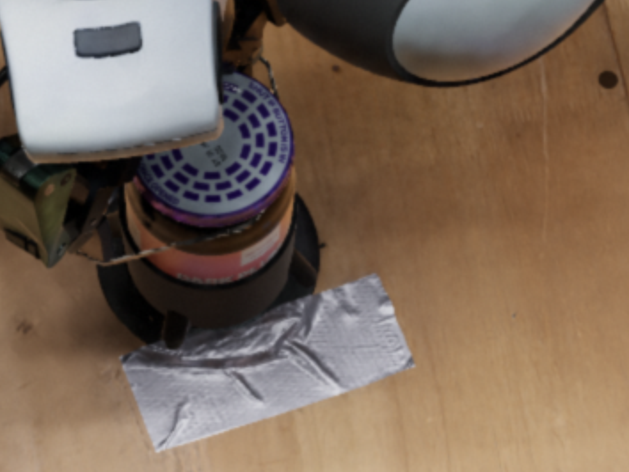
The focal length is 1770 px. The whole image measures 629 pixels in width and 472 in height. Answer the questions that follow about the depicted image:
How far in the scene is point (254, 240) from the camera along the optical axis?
720mm

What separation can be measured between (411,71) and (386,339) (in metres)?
0.356

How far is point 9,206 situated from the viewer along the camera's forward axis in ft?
2.157

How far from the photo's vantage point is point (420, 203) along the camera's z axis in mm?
843

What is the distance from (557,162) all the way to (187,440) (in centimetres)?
22.4

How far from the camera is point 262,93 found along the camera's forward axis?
706 millimetres

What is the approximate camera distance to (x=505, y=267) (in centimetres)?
83.4

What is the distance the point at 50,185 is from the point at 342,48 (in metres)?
0.198

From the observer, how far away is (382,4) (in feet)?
1.469

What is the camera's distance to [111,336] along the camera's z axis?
808 mm

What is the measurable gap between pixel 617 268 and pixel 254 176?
22.3 centimetres

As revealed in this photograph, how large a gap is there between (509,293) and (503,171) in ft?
0.204

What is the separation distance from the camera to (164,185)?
690 millimetres

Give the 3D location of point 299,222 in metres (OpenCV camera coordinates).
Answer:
(-0.007, -0.006, 0.828)

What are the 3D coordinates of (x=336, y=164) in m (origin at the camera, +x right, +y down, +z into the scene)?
(0.011, -0.034, 0.847)

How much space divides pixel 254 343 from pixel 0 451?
0.407 ft

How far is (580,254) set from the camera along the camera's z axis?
2.753 ft

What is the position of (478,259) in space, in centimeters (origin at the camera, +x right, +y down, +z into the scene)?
(7.7, 1.1, 83.4)
